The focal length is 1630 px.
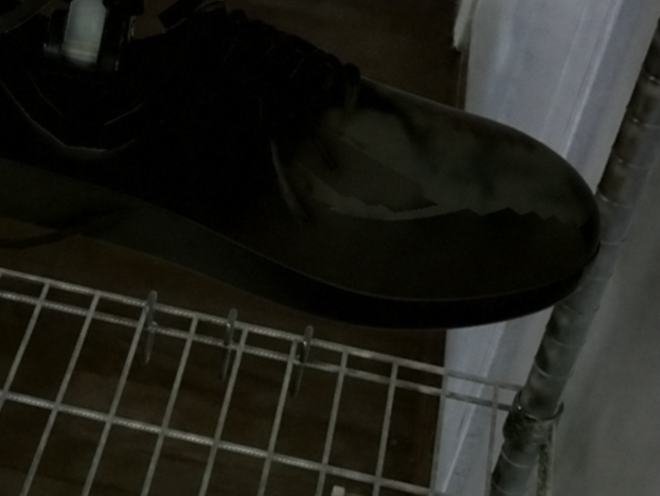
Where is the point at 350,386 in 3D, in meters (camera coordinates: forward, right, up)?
(1.761, 0.022, -0.150)

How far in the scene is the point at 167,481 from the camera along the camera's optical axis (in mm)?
1614

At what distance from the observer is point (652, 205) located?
36.41 inches

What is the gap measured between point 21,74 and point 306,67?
0.368 feet

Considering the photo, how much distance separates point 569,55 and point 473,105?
636 mm

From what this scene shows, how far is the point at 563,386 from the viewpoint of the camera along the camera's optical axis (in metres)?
0.928

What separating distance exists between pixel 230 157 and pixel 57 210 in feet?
0.277

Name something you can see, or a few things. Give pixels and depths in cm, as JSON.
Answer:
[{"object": "wire shelf rack", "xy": [629, 173], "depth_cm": 82.5}]

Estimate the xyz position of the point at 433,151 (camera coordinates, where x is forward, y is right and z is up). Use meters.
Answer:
(0.664, 0.042, 0.039)

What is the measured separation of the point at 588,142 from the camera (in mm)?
1149

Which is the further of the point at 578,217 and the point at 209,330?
the point at 209,330

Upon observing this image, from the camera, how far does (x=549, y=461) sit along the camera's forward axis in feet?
3.013

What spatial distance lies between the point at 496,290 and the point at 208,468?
25.1 centimetres

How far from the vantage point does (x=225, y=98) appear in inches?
25.10

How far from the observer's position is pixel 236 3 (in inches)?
89.69

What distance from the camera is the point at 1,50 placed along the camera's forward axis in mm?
620
